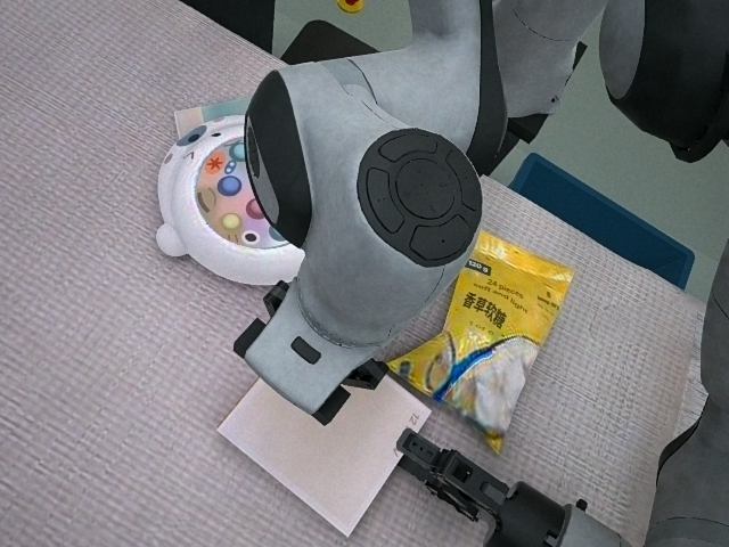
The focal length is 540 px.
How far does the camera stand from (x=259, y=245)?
1.964 ft

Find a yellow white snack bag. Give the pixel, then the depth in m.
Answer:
(506, 307), 0.671 m

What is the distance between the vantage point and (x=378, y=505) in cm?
58.9

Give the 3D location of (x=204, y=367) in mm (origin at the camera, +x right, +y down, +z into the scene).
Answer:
(-176, 103, 596)

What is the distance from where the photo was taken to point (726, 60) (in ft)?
0.805

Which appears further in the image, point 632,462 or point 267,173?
point 632,462

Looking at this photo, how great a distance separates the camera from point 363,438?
0.567 meters

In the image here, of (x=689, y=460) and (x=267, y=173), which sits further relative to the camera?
(x=689, y=460)

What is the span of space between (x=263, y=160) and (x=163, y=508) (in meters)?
0.408

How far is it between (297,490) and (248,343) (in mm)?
220

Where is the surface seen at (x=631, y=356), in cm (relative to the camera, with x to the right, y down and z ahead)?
(34.9, 10.8, 70.8)

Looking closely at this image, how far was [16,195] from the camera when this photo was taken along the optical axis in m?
0.613

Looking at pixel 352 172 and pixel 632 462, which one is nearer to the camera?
pixel 352 172

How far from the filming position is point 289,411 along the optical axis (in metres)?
0.560

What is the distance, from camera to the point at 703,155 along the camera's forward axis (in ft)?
0.914

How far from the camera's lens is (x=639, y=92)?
0.280m

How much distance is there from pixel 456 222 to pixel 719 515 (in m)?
0.337

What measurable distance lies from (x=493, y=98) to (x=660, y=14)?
111 millimetres
